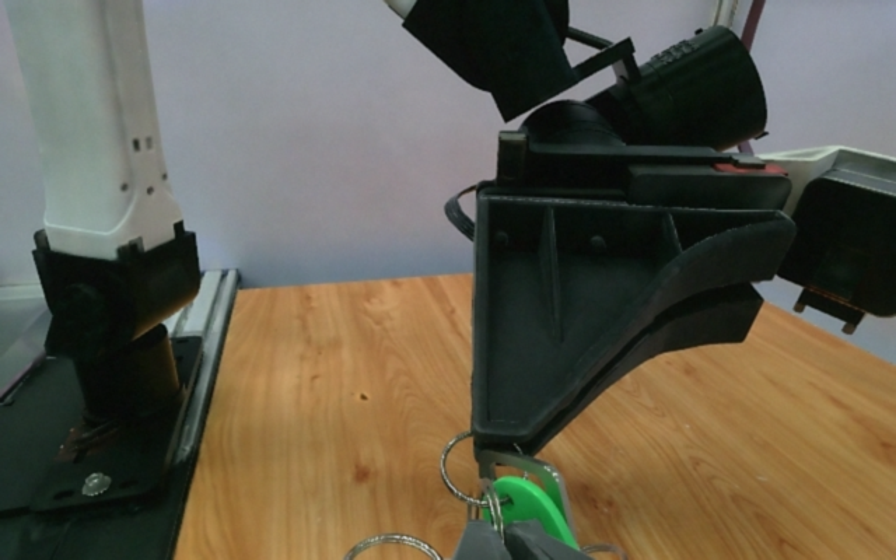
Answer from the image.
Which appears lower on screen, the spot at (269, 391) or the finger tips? The finger tips
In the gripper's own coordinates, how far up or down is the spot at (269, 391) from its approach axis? Down: 184 millimetres
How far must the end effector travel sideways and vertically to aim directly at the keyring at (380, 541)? Left: 24 millimetres / down: 20 millimetres
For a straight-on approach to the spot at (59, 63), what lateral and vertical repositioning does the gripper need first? Left: 217 millimetres / up: 82 millimetres
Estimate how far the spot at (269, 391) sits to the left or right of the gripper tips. Left: 170 millimetres
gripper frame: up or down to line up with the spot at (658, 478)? Down
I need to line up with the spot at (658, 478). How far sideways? Right: 149 millimetres
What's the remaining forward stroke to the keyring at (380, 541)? 9 millimetres
